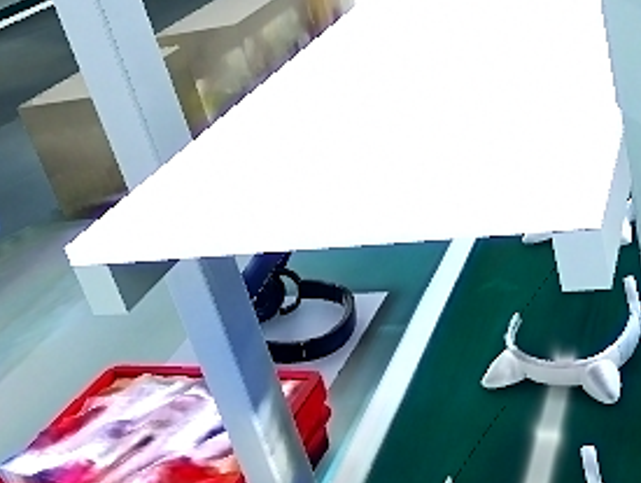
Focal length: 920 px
The range from the camera to the dark headset at (322, 344) is 46.1 inches.
The spot at (92, 66) and the dark headset at (322, 344) sit about 23.1 inches from each other.
The spot at (602, 271) sits 17.7 inches from the camera.
The range from the camera to the spot at (453, 234) is 18.6 inches.
From the viewpoint of this photo, the spot at (220, 218) is 21.7 inches away.
Seen from the camera, the spot at (313, 122) lies at a depth of 26.1 inches.
